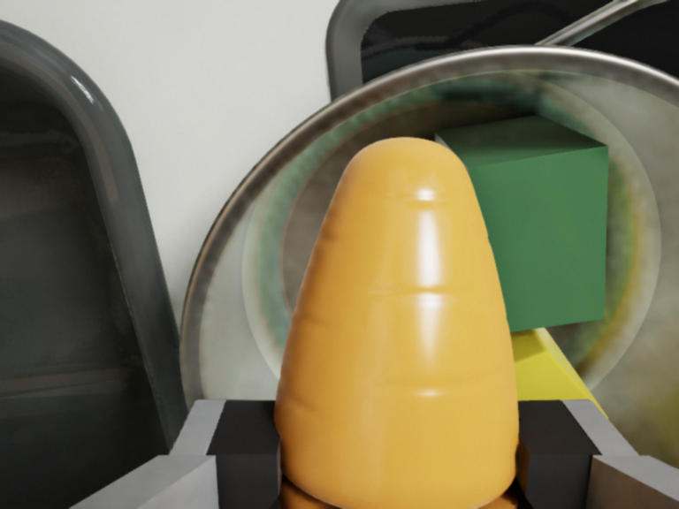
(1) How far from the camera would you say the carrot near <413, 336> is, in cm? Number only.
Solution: 6.9
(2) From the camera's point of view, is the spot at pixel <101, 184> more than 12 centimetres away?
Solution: Yes.
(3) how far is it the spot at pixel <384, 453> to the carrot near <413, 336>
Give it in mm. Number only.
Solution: 15
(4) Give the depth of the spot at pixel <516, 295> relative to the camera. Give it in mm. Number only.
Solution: 117
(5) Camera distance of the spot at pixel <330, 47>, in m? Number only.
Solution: 0.136
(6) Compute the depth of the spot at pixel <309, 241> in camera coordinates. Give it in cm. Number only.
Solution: 15.4
